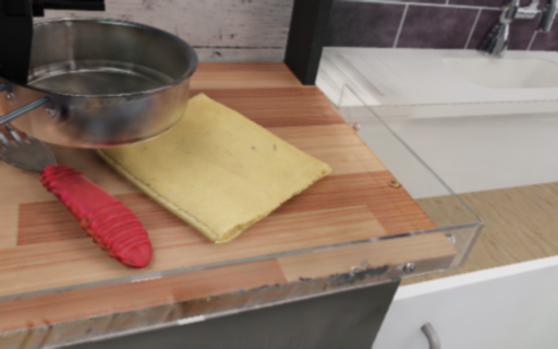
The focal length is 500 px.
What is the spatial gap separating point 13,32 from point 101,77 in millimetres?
74

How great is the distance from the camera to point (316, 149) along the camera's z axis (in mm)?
346

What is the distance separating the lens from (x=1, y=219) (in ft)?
0.806

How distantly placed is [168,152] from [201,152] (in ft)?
0.065

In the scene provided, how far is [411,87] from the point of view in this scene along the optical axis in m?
0.463

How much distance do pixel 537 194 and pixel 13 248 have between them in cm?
54.3

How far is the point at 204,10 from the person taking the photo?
1.332ft

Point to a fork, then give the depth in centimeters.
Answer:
(117, 231), 23.3 centimeters

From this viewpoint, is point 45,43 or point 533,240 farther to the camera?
point 533,240

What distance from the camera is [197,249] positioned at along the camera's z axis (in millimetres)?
251

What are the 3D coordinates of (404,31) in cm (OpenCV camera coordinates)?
(13.3, -15.2, 53.4)

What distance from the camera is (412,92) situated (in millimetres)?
455

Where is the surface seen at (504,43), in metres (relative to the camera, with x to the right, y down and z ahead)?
(0.250, -0.146, 0.560)

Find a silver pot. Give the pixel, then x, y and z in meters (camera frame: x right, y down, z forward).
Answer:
(104, 76), at (-0.101, -0.056, 0.291)

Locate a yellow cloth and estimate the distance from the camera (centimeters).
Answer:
(206,184), 28.0 centimeters

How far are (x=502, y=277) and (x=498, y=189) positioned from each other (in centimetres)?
14.8

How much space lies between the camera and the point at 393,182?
0.329m

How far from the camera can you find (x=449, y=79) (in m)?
0.495

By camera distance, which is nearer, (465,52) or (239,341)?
(239,341)

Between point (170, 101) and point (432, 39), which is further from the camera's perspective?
point (432, 39)
